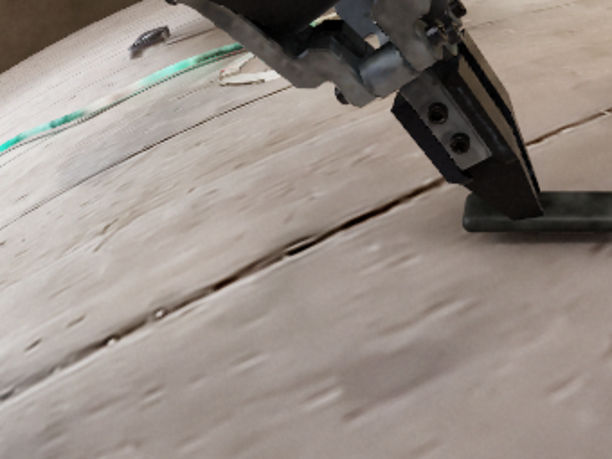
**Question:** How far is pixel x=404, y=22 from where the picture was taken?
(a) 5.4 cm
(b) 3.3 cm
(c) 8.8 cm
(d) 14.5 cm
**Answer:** c

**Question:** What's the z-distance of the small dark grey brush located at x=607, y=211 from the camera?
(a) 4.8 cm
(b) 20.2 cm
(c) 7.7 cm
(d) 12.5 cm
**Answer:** d

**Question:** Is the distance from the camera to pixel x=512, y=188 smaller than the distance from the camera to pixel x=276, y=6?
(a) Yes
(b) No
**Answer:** b

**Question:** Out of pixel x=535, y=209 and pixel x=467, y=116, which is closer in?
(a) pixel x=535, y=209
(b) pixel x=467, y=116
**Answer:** b

